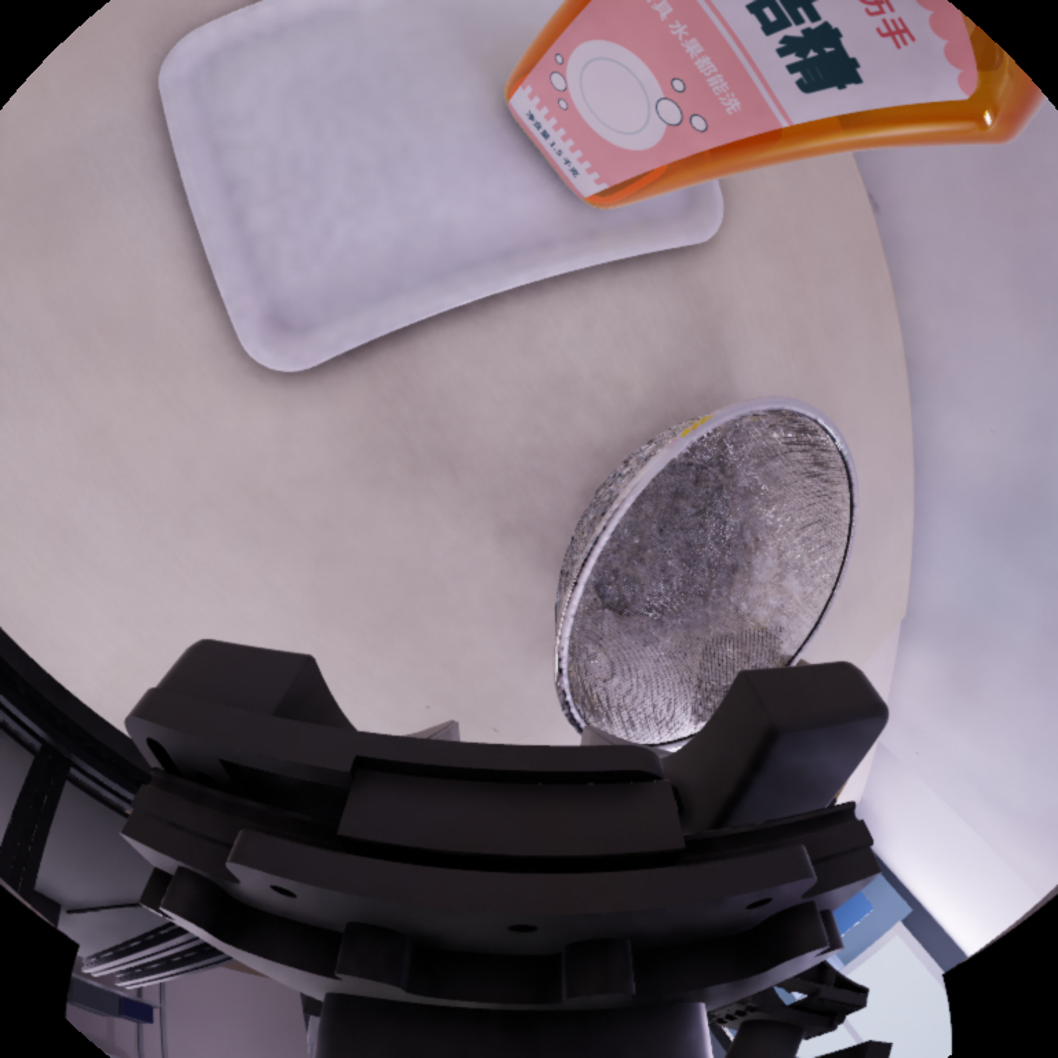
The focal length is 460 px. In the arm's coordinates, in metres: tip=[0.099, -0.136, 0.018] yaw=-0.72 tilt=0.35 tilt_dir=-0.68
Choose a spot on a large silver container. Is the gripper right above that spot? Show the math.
Large silver container: at (594, 547)
Where the gripper would land: (453, 573)
Gap right in the picture ≈ 0.042 m
Gap up in the picture ≈ 0.050 m
Picture right, in the arm's axes = (cos(yaw), sin(yaw)) = (cos(-0.72), sin(-0.72)) = (0.752, -0.659)
Picture up, in the arm's axes = (-sin(yaw), cos(yaw)) = (0.659, 0.752)
Move = gap right × picture right + gap up × picture up = 0.042 × (0.752, -0.659) + 0.050 × (0.659, 0.752) = (0.065, 0.010) m
New position = tip + move = (0.099, -0.136) + (0.065, 0.010) = (0.164, -0.126) m
Distance to move = √(0.065² + 0.010²) = 0.066 m
Lined up (within 0.02 m)? 0.066 ≥ 0.02, so no
